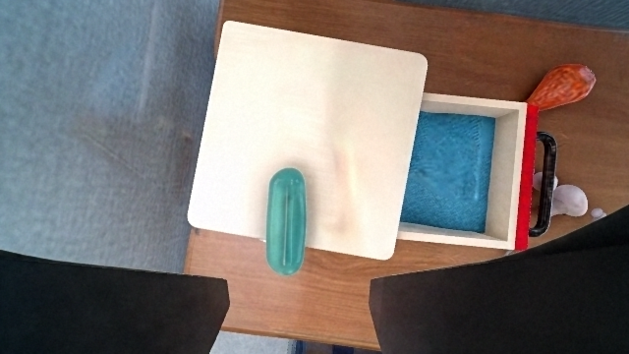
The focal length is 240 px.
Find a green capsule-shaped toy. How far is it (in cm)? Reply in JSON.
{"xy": [292, 200], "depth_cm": 14.2}
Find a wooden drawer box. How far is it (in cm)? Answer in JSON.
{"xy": [317, 128], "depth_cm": 16.9}
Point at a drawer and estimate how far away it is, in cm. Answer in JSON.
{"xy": [513, 214], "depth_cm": 18.3}
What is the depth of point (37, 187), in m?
0.166
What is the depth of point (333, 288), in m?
0.267
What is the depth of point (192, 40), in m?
0.289
